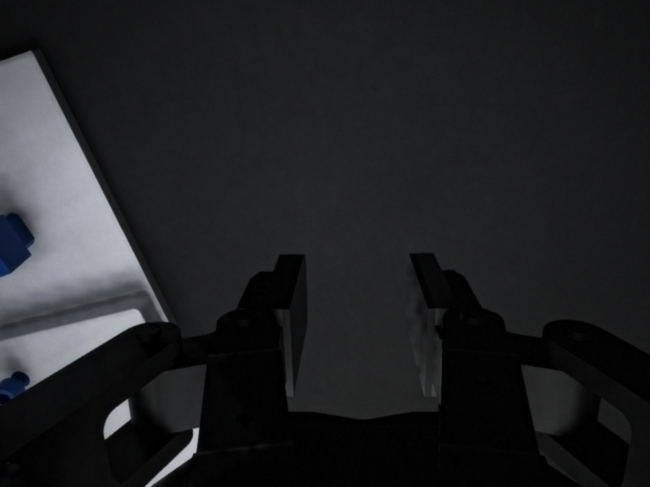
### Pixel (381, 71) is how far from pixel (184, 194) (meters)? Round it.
That's roughly 0.10 m.

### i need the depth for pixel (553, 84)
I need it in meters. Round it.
0.22 m, roughly.

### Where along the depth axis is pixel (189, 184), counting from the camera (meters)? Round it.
Its depth is about 0.25 m.

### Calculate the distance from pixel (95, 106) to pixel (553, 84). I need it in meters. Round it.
About 0.18 m.

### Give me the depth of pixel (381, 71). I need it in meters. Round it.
0.22 m or so.

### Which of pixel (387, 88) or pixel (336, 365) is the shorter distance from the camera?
The nearer one is pixel (387, 88).

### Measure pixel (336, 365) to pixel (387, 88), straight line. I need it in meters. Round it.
About 0.14 m apart.

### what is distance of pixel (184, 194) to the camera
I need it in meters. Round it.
Looks like 0.25 m.

